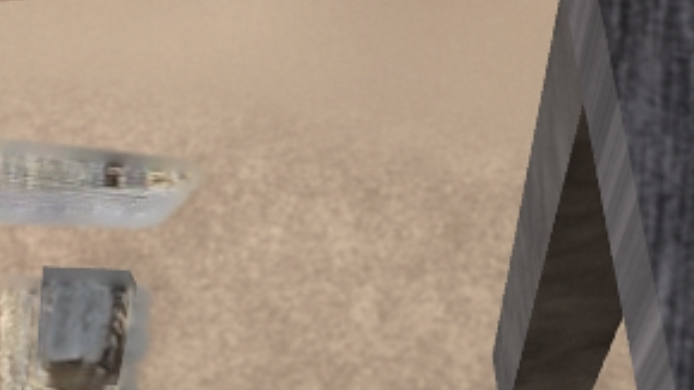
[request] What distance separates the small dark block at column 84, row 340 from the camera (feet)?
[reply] 4.3 ft
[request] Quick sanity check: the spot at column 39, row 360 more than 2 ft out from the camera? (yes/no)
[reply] Yes
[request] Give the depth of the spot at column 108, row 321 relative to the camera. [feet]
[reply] 4.4 ft
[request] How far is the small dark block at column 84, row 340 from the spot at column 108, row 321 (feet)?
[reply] 0.1 ft
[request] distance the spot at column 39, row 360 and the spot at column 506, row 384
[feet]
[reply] 1.4 ft
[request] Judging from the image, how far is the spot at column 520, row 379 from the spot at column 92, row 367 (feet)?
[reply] 1.3 ft
